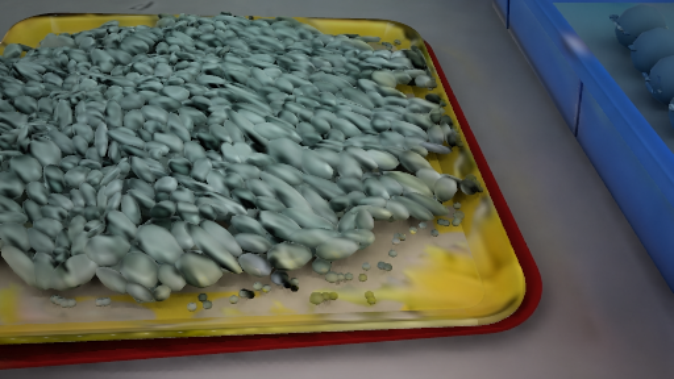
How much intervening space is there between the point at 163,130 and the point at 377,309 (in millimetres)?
126

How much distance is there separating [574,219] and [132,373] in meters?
0.200

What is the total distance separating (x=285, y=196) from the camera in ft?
0.903

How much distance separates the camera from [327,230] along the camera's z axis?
262 mm

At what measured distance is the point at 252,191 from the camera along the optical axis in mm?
274

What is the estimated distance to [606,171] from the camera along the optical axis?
31.1 centimetres

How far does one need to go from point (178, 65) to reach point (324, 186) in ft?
0.384

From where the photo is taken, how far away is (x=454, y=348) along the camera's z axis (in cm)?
23.9

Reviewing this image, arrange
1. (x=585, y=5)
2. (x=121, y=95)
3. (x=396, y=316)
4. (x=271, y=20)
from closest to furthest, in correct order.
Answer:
(x=396, y=316), (x=121, y=95), (x=271, y=20), (x=585, y=5)

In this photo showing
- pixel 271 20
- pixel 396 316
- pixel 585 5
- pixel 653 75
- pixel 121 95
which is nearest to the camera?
pixel 396 316

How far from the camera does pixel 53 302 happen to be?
0.762 feet

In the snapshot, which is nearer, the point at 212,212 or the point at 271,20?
the point at 212,212

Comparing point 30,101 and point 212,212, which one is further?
point 30,101

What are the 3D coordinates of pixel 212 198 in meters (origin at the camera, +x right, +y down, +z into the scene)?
(-0.050, 0.003, 0.263)

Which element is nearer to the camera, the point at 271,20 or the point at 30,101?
the point at 30,101

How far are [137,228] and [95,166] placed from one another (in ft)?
0.149

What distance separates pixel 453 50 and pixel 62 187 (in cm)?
25.6

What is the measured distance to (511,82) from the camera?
38.9 cm

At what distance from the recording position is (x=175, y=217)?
0.257 m

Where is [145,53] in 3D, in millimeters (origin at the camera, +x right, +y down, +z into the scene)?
(-106, -76, 361)

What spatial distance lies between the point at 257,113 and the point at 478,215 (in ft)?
0.367

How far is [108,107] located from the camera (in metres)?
0.295

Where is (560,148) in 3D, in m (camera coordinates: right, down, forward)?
(0.117, -0.022, 0.339)
